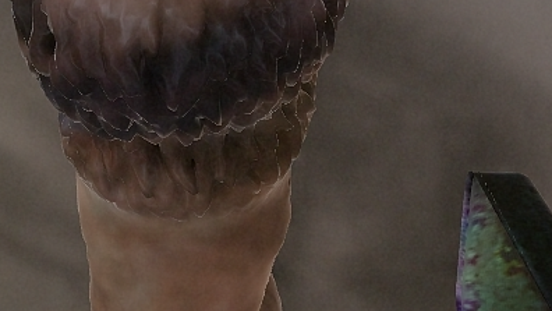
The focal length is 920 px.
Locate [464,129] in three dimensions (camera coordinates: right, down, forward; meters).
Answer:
(0.033, -0.005, 0.162)

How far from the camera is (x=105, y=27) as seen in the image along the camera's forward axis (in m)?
0.07

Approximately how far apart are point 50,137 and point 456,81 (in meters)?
0.07

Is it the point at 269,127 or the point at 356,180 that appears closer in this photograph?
the point at 269,127

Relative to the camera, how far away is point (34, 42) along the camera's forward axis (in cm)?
8.2

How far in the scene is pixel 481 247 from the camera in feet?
0.37

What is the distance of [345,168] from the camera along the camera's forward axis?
16.4cm

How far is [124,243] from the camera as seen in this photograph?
11.2cm

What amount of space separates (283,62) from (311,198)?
8.3cm

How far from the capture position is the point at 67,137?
0.10 meters

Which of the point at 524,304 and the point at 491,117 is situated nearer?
the point at 524,304

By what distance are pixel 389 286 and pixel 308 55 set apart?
0.09 meters

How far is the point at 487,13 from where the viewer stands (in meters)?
0.15

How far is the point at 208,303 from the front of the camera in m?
0.12

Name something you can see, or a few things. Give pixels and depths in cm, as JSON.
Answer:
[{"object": "lion statue", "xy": [198, 84], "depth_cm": 7.9}]

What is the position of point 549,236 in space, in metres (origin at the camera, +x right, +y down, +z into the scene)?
(0.029, 0.009, 0.100)
